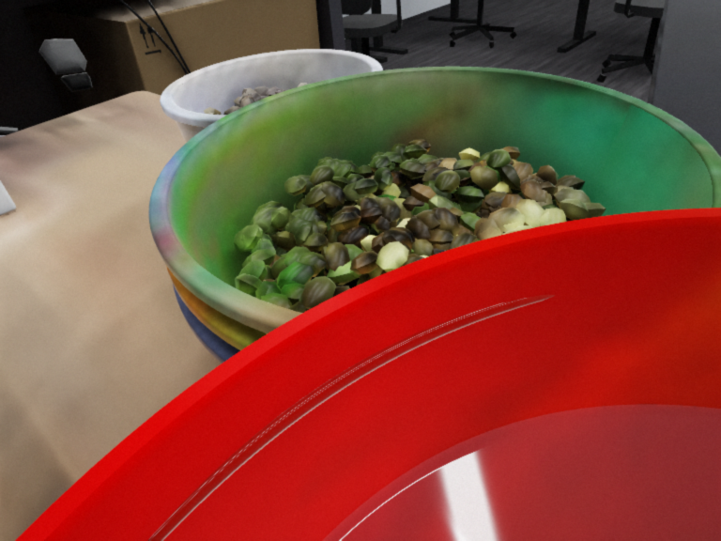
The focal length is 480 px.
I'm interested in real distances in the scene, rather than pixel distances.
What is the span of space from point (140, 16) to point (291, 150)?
62.7 centimetres

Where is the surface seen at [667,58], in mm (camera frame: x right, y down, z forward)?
(199, -137, 313)

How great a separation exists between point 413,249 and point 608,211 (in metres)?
0.056

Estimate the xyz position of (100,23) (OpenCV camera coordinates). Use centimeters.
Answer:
(-35.4, -33.7, 65.8)

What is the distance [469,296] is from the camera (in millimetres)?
56

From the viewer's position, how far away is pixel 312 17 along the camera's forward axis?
824mm

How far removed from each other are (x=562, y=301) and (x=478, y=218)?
70 mm

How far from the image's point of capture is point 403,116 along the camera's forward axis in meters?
0.163

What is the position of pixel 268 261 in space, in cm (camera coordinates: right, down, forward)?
(-2.3, -0.2, 12.0)

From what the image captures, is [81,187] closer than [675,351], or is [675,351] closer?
[675,351]

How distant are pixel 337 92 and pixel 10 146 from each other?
262mm

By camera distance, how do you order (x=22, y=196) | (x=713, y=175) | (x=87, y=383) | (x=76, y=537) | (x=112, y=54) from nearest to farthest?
(x=76, y=537) → (x=713, y=175) → (x=87, y=383) → (x=22, y=196) → (x=112, y=54)

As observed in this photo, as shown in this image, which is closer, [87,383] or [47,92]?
[87,383]

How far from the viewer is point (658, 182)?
0.113 meters

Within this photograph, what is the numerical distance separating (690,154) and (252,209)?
0.111m

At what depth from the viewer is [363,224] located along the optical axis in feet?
0.438

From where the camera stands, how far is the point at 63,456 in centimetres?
12.9

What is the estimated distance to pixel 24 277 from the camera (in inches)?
7.65

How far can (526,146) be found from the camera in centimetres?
15.3

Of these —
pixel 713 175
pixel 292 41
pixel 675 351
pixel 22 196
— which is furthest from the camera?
pixel 292 41

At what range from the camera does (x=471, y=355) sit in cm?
6.1

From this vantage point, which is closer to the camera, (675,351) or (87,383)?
(675,351)

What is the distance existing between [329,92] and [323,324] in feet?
0.411
